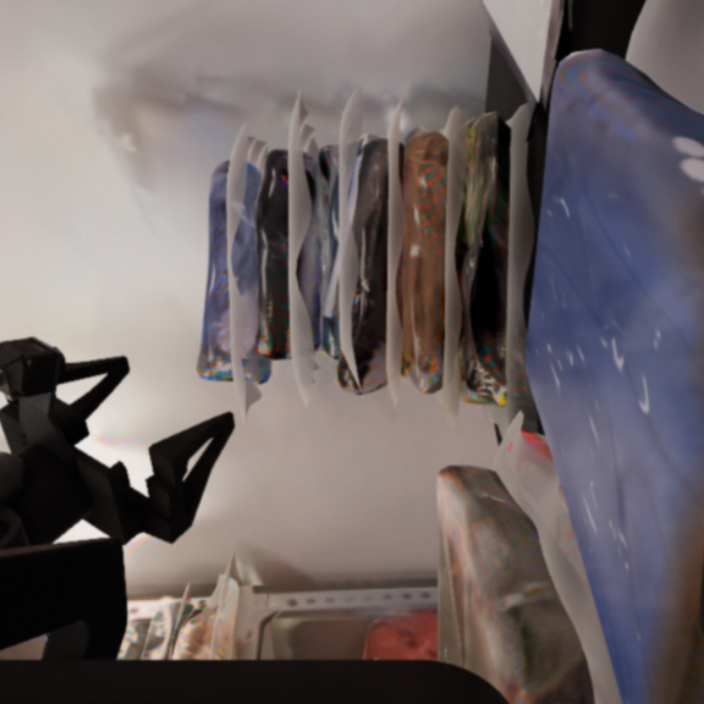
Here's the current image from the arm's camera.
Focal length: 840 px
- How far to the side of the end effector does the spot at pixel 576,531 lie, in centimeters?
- 5.8 cm right
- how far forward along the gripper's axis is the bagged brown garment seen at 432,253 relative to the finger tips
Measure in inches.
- 17.4 in
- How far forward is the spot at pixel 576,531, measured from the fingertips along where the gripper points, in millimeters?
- 156 mm
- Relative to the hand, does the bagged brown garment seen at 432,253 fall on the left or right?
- right
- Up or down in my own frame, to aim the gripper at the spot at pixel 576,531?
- down
